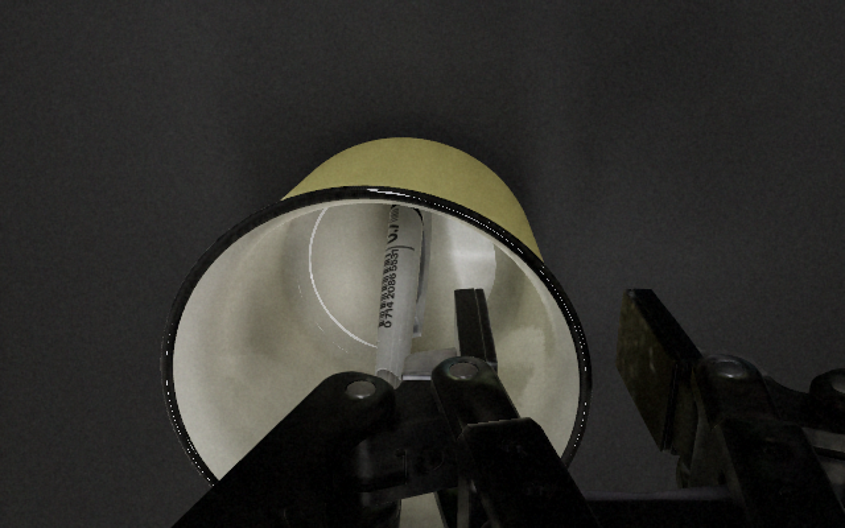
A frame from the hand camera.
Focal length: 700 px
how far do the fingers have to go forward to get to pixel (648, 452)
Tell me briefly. 2.3 inches more.
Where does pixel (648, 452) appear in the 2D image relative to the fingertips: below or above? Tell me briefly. Pixel (648, 452) appears below the fingertips in the 2D image.
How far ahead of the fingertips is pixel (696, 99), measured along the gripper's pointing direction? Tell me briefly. Around 2.4 inches to go.
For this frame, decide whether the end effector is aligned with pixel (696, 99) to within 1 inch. No.
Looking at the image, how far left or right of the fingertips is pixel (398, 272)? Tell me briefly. From here, 1.5 inches to the left.
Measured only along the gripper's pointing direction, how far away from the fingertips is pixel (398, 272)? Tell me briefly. Close to 0.8 inches.
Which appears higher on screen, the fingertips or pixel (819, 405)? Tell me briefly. The fingertips are higher in the picture.
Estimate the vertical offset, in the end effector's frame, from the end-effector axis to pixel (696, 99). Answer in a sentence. The gripper's vertical error to pixel (696, 99), expressed in its own frame, is 1.8 inches up.
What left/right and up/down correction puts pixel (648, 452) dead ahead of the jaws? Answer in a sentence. Correction is 2.1 inches to the right and 3.3 inches down.
